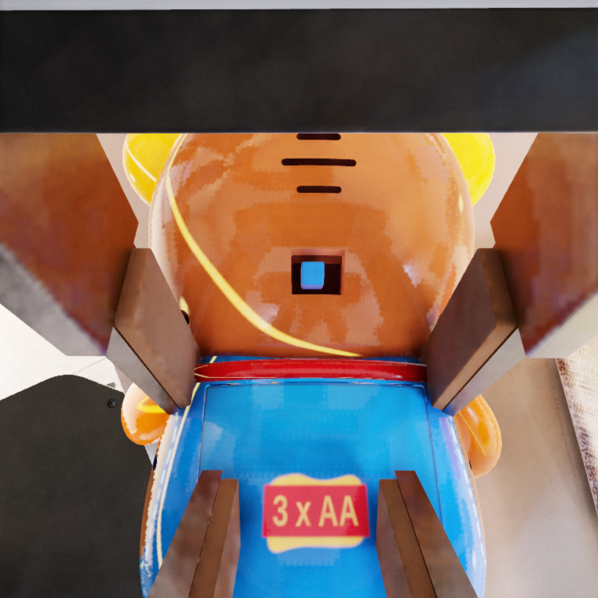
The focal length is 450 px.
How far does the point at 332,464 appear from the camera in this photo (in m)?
0.091

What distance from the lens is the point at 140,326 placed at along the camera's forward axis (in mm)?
72

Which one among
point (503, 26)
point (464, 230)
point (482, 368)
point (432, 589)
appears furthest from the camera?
point (464, 230)

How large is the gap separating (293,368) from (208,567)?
0.046 metres

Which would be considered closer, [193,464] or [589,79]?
[589,79]

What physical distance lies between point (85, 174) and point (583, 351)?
0.532 feet

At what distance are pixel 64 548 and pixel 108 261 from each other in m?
0.679

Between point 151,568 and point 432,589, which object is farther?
point 151,568

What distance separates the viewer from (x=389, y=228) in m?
0.097

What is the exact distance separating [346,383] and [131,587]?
2.083 ft

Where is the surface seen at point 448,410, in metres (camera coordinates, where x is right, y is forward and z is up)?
(0.035, 0.105, -0.026)

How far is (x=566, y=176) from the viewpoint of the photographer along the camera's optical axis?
5.6 cm

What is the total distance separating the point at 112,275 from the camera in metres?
0.069

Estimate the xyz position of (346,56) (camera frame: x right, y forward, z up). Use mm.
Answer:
(2, 18, 10)

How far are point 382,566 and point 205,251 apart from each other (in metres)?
0.071

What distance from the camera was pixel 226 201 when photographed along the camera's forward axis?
99 millimetres

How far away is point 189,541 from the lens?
0.066 meters

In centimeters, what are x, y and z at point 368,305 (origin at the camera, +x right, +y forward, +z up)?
(1.5, 9.9, -0.1)

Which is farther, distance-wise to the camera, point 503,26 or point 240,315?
point 240,315

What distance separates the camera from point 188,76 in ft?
0.062

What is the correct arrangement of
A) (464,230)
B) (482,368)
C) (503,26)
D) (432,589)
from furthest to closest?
(464,230), (482,368), (432,589), (503,26)

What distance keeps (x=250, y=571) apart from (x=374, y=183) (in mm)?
81

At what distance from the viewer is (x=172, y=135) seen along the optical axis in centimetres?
13.9
